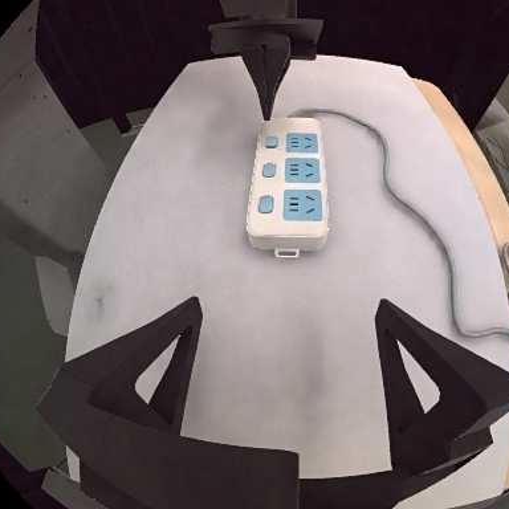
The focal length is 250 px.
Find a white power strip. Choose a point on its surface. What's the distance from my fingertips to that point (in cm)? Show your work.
Where the fingertips would meet: pixel (287, 309), depth ≈ 11.7 cm
White power strip: pixel (297, 147), depth ≈ 24.4 cm
Forward = object depth - fingertip depth = 24.4 - 11.7 = 12.7 cm
Right of the fingertips ≈ 1.2 cm
Down from the fingertips ≈ -13.9 cm
Distance = √(forward² + right² + down²) = √(12.7² + 1.2² + (-13.9)²) = 18.9 cm
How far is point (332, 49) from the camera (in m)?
1.071
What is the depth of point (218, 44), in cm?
15.8
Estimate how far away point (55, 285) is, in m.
0.460
